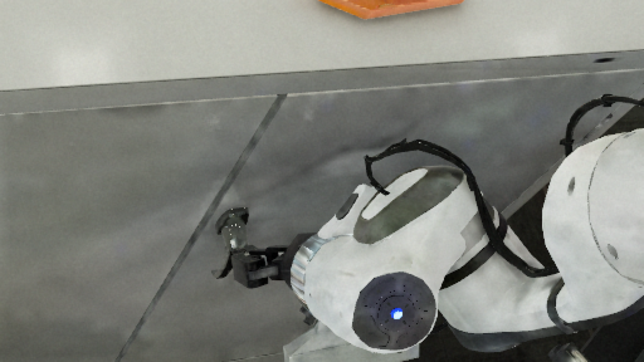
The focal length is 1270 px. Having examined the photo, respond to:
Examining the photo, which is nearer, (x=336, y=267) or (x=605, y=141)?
(x=605, y=141)

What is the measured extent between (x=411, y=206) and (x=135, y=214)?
391 millimetres

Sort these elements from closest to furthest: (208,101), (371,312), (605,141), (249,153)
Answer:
(605,141), (371,312), (208,101), (249,153)

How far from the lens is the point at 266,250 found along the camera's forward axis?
1294mm

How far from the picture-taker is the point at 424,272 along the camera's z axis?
1.044 metres

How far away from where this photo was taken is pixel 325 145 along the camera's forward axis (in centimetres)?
130.3

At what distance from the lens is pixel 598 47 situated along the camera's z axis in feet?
4.148

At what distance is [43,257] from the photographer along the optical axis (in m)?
1.404

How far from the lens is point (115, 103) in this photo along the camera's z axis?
1103 mm

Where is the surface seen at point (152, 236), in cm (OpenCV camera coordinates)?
(-19.0, 6.3, 143.1)

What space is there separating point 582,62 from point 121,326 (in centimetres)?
75.7

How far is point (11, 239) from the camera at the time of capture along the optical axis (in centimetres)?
133.4

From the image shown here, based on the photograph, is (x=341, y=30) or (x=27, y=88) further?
(x=341, y=30)

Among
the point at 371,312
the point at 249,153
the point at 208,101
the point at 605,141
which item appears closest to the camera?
the point at 605,141

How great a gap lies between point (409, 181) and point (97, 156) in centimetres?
30.2

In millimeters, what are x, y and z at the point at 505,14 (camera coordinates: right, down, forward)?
(179, -163, 1243)

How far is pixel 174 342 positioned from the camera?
1.837 metres

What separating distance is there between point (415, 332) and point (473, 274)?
81 mm

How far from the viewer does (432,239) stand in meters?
1.061

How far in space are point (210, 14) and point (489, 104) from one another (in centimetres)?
33.6

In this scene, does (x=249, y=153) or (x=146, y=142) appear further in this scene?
(x=249, y=153)

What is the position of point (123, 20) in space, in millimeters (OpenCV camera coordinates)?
(-171, -138, 1099)

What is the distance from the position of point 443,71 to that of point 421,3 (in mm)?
68
